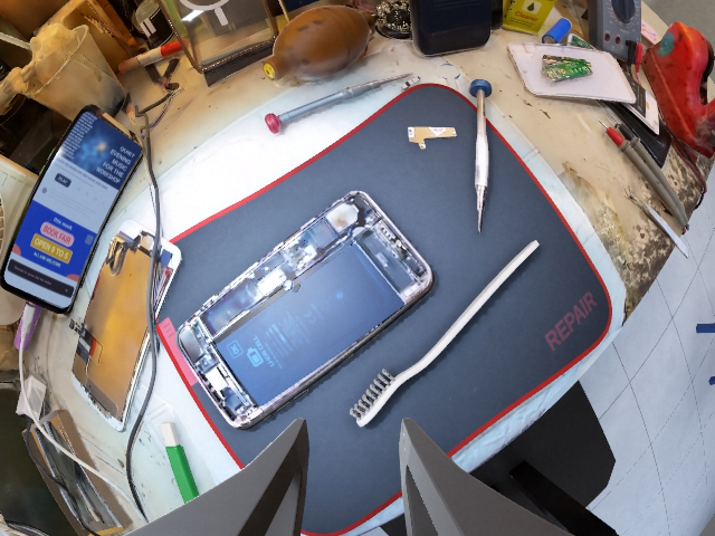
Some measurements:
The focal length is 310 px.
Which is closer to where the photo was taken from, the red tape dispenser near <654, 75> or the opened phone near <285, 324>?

opened phone

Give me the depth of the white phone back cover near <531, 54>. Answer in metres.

0.216

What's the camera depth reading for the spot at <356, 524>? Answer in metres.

0.157

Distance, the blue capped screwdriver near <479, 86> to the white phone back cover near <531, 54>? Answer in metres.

0.101

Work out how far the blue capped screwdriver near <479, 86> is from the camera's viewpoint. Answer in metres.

0.195

